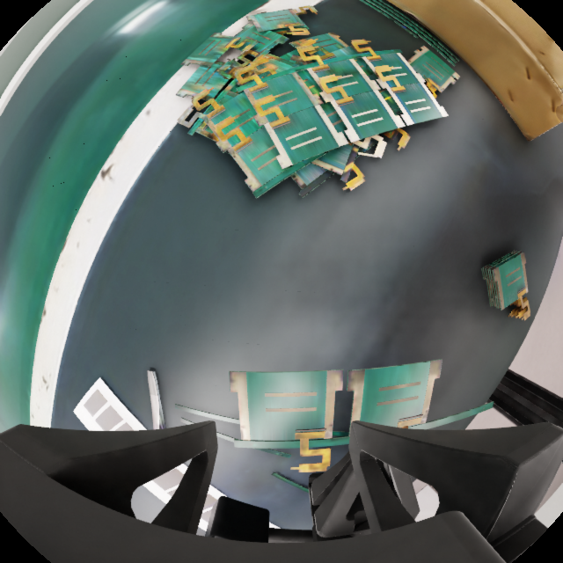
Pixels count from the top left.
how far is it the green circuit board at (317,135) to the surface at (396,424)
(in inches) Digits only.
7.5
what's the real distance the surface at (262,155) to the surface at (112,334)
(in inches) Digits only.
7.9
How far does the camera sit from the green circuit board at (317,135) in inches? Digits only.
6.2
